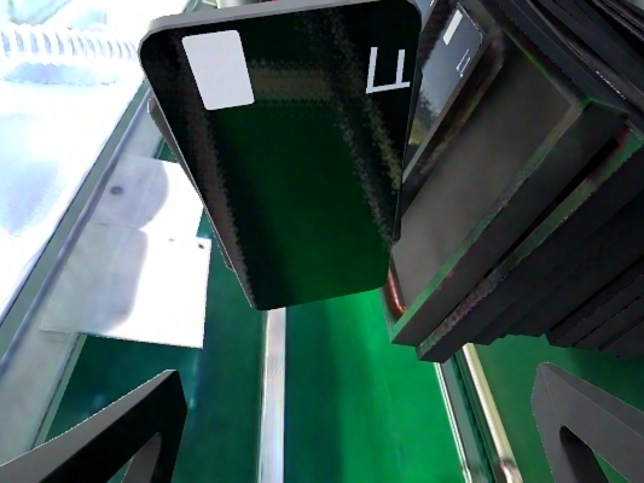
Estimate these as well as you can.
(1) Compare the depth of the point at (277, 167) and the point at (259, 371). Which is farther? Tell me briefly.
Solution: The point at (259, 371) is more distant.
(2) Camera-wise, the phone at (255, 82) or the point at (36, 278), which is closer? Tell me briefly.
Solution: Looks like the phone at (255, 82).
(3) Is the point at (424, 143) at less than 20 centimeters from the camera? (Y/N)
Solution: N
